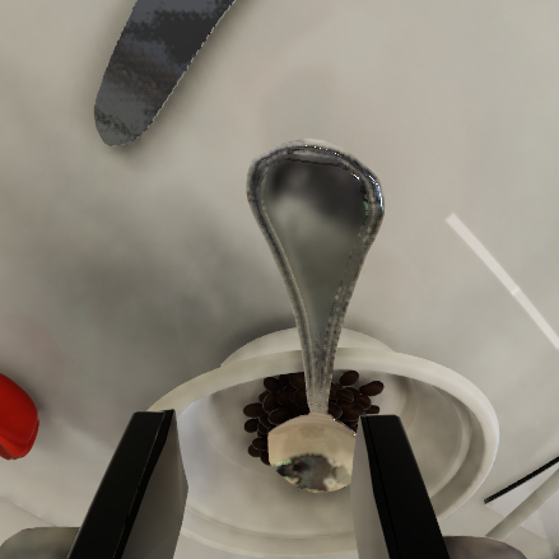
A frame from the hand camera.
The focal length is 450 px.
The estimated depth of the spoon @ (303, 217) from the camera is 75 mm.
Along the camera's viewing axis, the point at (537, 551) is 359 mm out.
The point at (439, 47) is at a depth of 130 mm.
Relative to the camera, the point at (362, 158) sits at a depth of 153 mm.
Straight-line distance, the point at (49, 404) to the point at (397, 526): 238 mm.
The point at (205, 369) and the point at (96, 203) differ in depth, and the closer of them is the point at (96, 203).
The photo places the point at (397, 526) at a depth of 48 mm.
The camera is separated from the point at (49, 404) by 229 mm.
